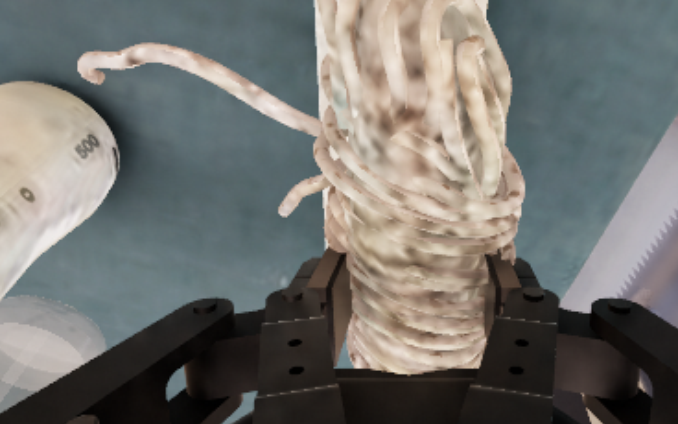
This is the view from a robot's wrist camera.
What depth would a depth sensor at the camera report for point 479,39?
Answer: ~112 mm
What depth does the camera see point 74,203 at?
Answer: ~233 mm
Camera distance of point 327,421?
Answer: ~74 mm
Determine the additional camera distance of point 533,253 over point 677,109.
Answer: ~54 mm
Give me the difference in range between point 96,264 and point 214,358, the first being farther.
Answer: ~190 mm
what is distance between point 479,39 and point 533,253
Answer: ~193 mm
